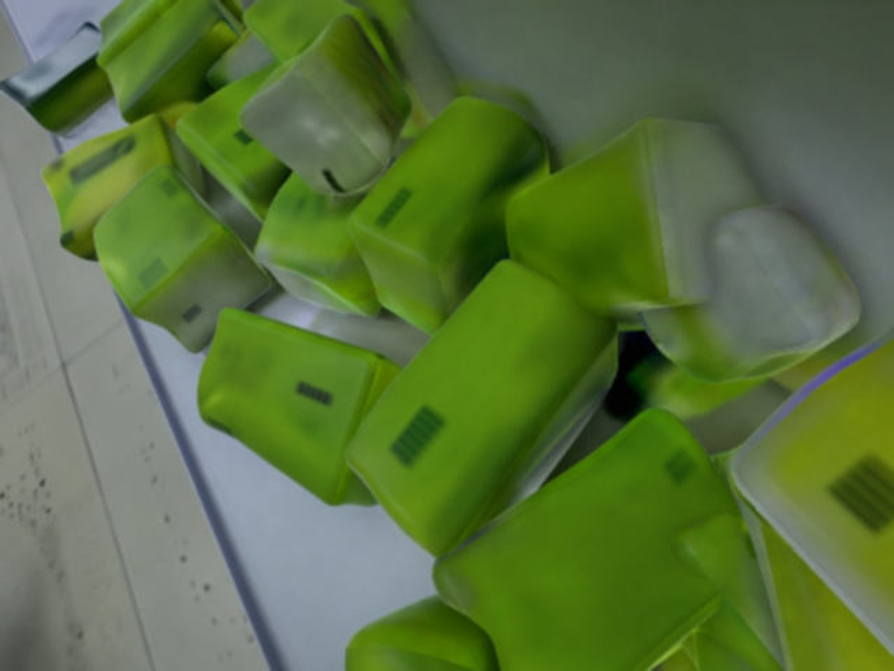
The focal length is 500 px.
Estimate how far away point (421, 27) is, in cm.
28.9
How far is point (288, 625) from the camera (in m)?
0.255
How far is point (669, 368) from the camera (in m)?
0.262
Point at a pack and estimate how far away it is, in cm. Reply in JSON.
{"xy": [323, 119], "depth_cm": 23.1}
